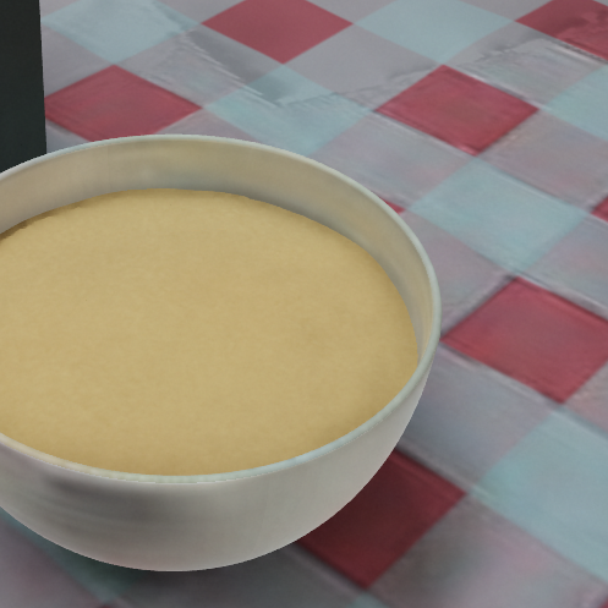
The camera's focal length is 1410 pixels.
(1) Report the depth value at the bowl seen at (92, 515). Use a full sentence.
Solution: The z-distance from the camera to the bowl seen at (92, 515) is 267 mm.
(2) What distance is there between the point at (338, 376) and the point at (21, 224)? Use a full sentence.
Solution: The vector from the point at (338, 376) to the point at (21, 224) has a length of 90 mm.
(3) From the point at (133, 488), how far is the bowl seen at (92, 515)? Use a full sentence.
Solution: The distance from the point at (133, 488) to the bowl seen at (92, 515) is 14 mm.
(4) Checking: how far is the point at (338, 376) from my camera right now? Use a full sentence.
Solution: Seen from the camera, the point at (338, 376) lies at a depth of 300 mm.
